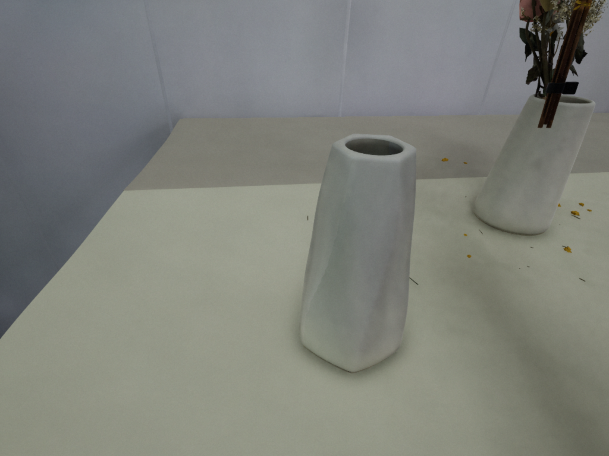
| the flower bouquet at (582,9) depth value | 13.7cm. |
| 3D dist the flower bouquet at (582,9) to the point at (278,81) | 67.1cm. |
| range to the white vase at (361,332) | 18.5cm. |
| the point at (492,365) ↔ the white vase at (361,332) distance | 10.6cm. |
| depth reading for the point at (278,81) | 73.1cm. |
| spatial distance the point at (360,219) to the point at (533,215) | 28.4cm. |
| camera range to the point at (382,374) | 20.8cm. |
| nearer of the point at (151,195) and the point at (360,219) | The point at (360,219). |
